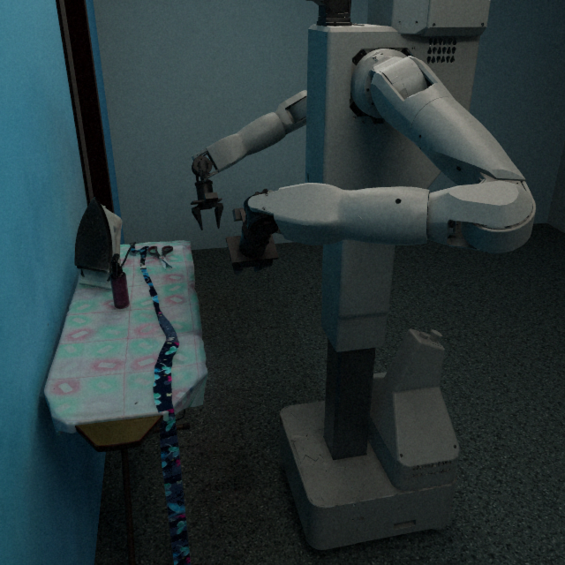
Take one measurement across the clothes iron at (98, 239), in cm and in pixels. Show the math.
Real span: about 24.7 cm
Opposite edges: (90, 286), (105, 207)
Span in pixels = sqrt((105 - 90)^2 + (286 - 207)^2) = 80 px
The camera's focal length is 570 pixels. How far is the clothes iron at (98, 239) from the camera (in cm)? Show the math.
Distance = focal length * real span / span in pixels = 570 * 24.7 / 80 = 176.0 cm
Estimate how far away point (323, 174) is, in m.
1.442
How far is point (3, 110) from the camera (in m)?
1.255
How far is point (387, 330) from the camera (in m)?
3.151
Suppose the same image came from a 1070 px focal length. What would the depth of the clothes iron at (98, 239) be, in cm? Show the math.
Distance = focal length * real span / span in pixels = 1070 * 24.7 / 80 = 330.4 cm
